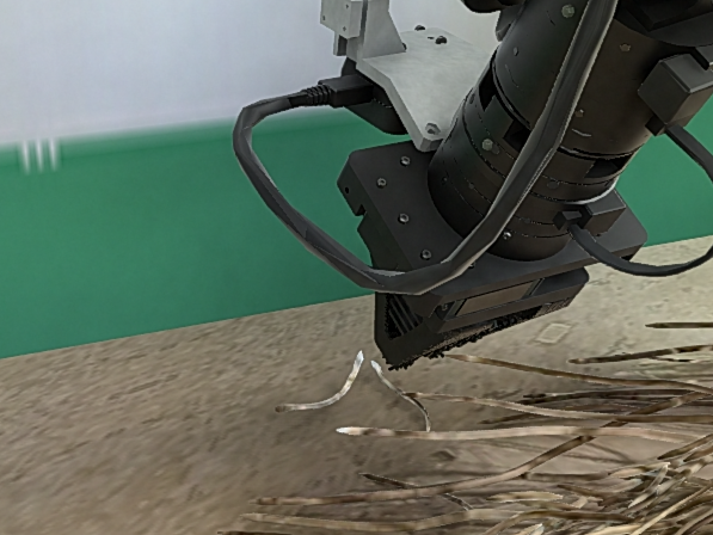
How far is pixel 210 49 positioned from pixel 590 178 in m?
0.239

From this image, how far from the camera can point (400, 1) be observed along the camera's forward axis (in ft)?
2.061

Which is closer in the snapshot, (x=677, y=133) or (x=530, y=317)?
(x=677, y=133)

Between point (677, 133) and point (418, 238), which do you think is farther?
point (418, 238)

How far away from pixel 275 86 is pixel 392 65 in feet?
0.464

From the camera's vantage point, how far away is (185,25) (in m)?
0.583

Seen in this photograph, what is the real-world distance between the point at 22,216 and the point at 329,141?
0.156 m

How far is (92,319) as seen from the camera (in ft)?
1.977

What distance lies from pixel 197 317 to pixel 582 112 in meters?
0.287

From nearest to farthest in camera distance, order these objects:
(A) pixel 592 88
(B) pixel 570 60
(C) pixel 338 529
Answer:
(B) pixel 570 60
(A) pixel 592 88
(C) pixel 338 529

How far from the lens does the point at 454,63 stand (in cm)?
48.8

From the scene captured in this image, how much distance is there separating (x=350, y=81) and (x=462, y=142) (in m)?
0.083

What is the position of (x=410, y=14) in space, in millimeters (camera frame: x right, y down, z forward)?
(26, -125, 632)

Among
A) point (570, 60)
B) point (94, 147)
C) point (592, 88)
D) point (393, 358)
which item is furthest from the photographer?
point (94, 147)

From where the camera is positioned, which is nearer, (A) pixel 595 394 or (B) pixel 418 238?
(B) pixel 418 238

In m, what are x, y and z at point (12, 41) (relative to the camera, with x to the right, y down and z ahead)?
(-0.151, -0.100, 0.551)

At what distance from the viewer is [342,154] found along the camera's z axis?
0.637m

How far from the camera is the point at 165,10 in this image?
57.7 centimetres

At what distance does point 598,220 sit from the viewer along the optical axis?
0.429 meters

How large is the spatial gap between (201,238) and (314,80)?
9.5 centimetres

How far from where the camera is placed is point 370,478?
469 millimetres

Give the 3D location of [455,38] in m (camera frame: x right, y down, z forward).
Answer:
(0.039, -0.091, 0.513)

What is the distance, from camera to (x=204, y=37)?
1.933 ft
